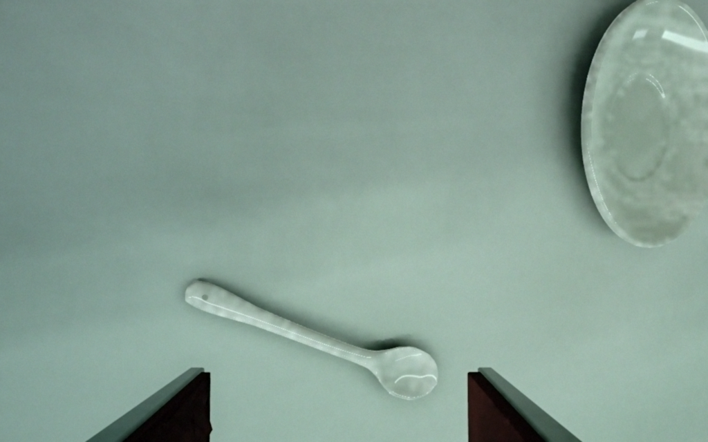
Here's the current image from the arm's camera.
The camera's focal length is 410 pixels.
Prompt: Quick check: how far is point x=632, y=282 from the white spoon at pixel x=402, y=375?
Response: 194 mm.

Prompt: Of the white spoon at pixel x=402, y=375 and point x=632, y=282, which sits deeper in the scene?
Response: Point x=632, y=282.

Prompt: What is the true 3D distance from point x=532, y=197 to point x=508, y=77?
Response: 66 mm.

Prompt: Checking: how far is point x=532, y=197 from my camera right now?
Response: 230 mm.

Prompt: Please determine how far apart point x=408, y=273 and point x=131, y=232 are.
Response: 118 mm.

Prompt: Where along the depth axis is point x=131, y=232, counting from the camera?
Response: 141 mm.

Prompt: Point x=390, y=48 is how far from the camera?
Response: 181 mm.

